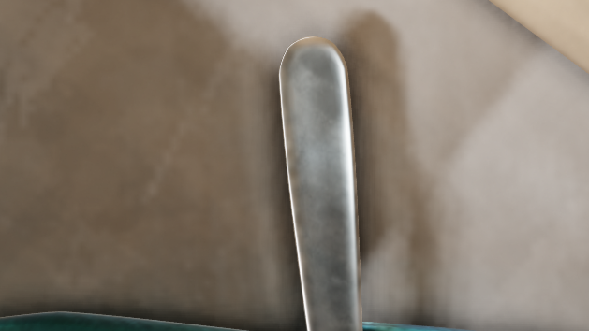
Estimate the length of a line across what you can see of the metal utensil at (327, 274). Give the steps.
Physical size ≈ 1.1 cm
Edges: (299, 277), (360, 272)
Size in pixels = √((360 - 299)² + (277 - 272)²) = 61 px
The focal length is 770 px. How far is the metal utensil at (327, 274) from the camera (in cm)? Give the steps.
Depth = focal length · physical size / size in pixels = 770 · 1.1 / 61 = 13.9 cm
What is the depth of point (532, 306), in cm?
14.9
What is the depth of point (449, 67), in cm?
15.2
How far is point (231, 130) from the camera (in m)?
0.16
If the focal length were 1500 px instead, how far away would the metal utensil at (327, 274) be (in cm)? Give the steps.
Depth = focal length · physical size / size in pixels = 1500 · 1.1 / 61 = 27.0 cm
